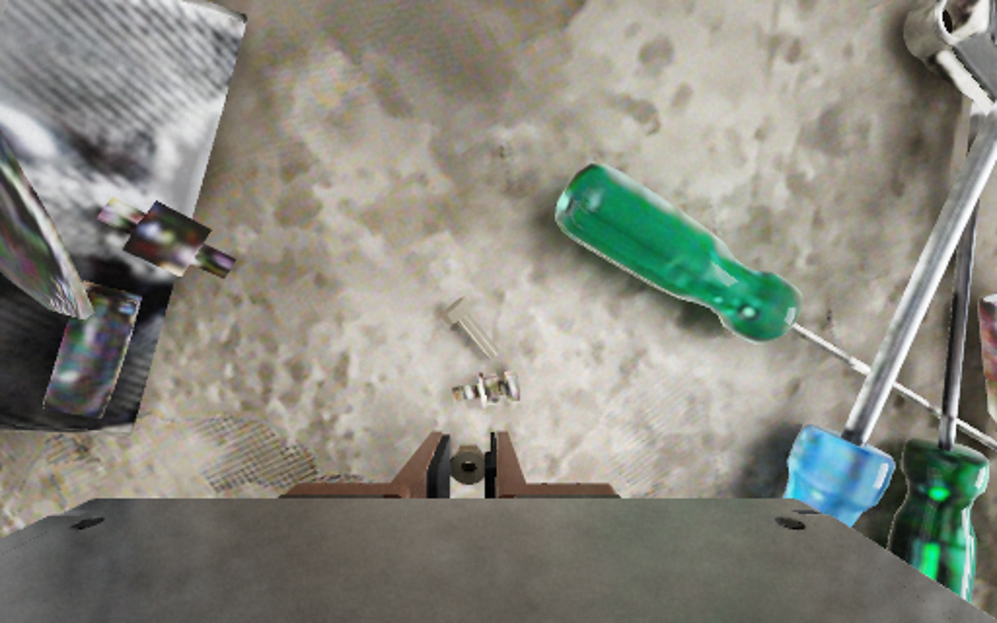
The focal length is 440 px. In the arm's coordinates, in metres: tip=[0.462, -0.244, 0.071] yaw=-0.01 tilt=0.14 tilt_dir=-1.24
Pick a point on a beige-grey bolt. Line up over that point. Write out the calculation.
Beige-grey bolt: pixel (462, 310)
Where the gripper would land: (470, 439)
Offset right in the image ~ -0.003 m
Offset up in the image ~ 0.057 m
Image right, in the arm's axes = (cos(yaw), sin(yaw)) = (cos(-0.01), sin(-0.01)) = (1.000, -0.010)
Image up, in the arm's axes = (-sin(yaw), cos(yaw)) = (0.010, 1.000)
Move = offset right * image right + offset up * image up = -0.003 * (1.000, -0.010) + 0.057 * (0.010, 1.000) = (-0.002, 0.057) m
Target = tip + move = (0.462, -0.244) + (-0.002, 0.057) = (0.460, -0.187) m
Distance to move = sqrt((-0.002)**2 + 0.057**2) = 0.057 m
Lined up to begin with (within 0.02 m)? 0.057 >= 0.02, so no
